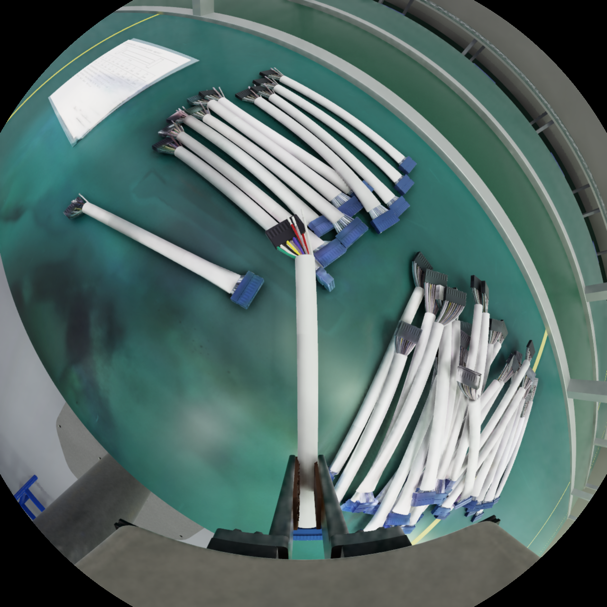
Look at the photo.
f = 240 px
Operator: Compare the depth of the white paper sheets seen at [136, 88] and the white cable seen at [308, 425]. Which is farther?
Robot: white paper sheets
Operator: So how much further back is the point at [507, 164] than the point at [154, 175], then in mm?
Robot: 144
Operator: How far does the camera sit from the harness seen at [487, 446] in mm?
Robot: 210
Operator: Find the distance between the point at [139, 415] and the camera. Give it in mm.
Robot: 165
